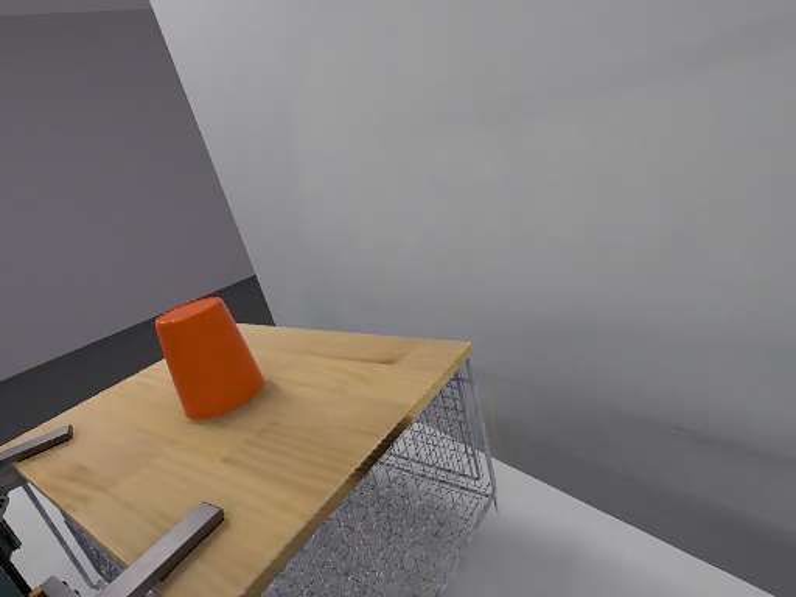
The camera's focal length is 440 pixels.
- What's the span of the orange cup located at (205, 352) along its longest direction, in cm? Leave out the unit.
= 9.9
